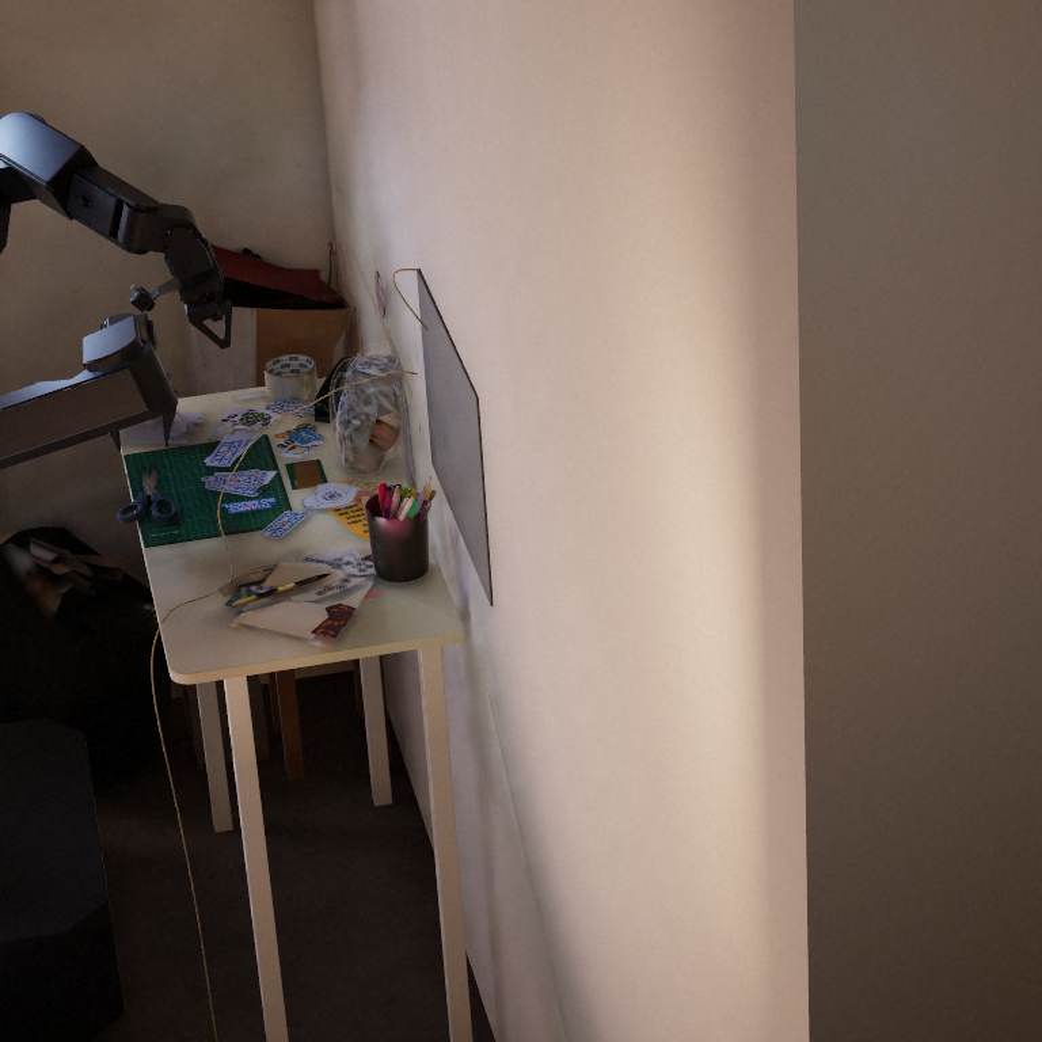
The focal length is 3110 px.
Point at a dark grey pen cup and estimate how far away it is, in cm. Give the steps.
Pixel: (398, 543)
Endpoints: (369, 539), (428, 537)
Span in pixels = √((428 - 369)² + (539 - 537)²) = 59 px
Real span ≈ 8.2 cm
Depth = focal length · real span / span in pixels = 3110 · 8.2 / 59 = 432.2 cm
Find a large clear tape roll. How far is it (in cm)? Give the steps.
Pixel: (291, 372)
Endpoints: (264, 377), (317, 377)
Span in pixels = 317 - 264 = 53 px
Real span ≈ 8.1 cm
Depth = focal length · real span / span in pixels = 3110 · 8.1 / 53 = 475.3 cm
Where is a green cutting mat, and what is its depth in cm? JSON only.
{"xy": [183, 467], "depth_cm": 468.5}
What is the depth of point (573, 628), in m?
3.42
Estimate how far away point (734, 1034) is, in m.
2.87
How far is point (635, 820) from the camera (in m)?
3.21
